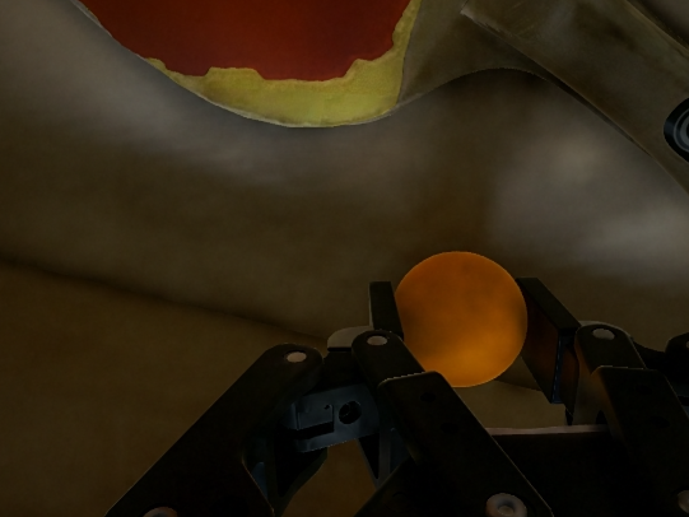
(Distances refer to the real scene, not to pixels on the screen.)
Operator: Determine the distance from pixel (321, 427) to pixel (469, 456).
Robot: 0.049m
Operator: I'd like the distance from the camera to pixel (321, 427).
Robot: 0.122m
Operator: Measured from the camera, is pixel (615, 10) farther than pixel (233, 318)? Answer yes or no.
Robot: no
